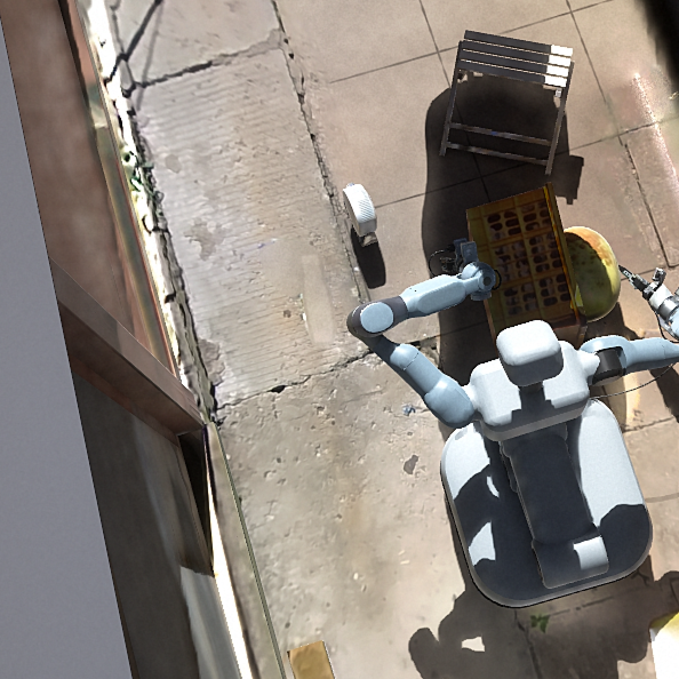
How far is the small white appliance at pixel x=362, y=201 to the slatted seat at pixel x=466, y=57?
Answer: 0.59 m
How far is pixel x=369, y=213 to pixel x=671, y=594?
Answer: 1.57 m
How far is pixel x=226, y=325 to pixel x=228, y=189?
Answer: 0.49 m
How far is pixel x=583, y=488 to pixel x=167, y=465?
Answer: 1.28 m
